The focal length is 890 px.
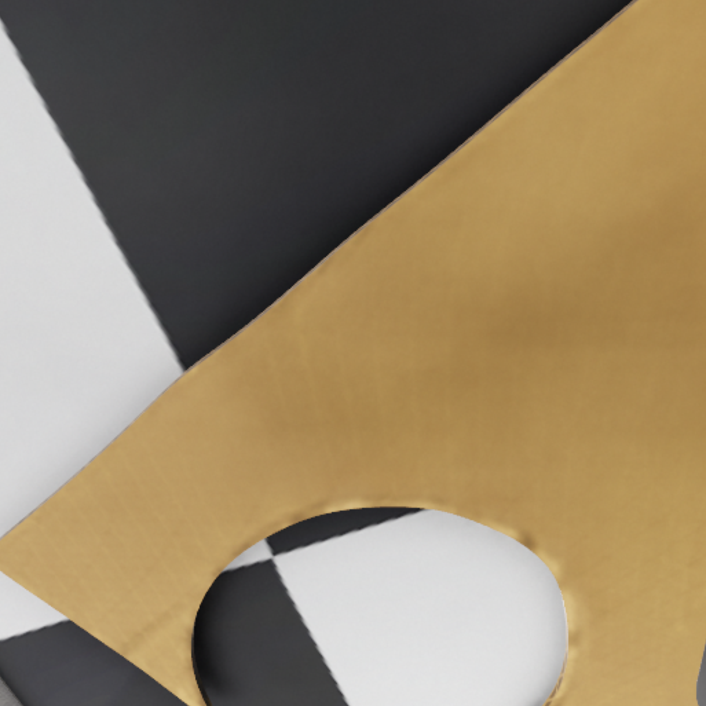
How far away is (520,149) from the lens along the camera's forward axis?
132 millimetres

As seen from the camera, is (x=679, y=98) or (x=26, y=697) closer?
(x=679, y=98)

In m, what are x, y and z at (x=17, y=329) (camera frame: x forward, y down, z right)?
(0.150, -0.004, -0.057)

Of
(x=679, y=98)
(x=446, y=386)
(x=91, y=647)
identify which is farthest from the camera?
(x=91, y=647)

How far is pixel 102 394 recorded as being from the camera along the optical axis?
0.155 m

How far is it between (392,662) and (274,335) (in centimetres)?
7.9

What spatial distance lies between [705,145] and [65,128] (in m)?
0.096

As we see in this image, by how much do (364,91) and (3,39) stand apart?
0.174 feet

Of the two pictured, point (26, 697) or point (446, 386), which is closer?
point (446, 386)

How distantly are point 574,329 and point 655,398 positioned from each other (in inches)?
0.77

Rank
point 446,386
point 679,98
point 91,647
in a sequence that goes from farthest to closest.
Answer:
point 91,647 > point 446,386 > point 679,98

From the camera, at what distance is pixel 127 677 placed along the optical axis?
18.4cm

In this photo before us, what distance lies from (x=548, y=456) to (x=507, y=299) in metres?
0.031

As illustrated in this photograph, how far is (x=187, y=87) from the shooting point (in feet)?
0.437

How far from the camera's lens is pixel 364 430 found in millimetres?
152

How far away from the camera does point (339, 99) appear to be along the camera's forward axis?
134 millimetres

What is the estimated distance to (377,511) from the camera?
16.5 cm

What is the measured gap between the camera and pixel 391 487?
0.157 metres

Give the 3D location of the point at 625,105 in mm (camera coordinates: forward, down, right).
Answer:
(129, -36, 40)

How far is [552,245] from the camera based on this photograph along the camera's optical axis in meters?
0.138

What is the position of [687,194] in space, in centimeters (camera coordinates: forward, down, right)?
(13.4, -2.4, 5.1)

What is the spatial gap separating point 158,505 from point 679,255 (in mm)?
99

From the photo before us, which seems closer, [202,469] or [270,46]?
[270,46]
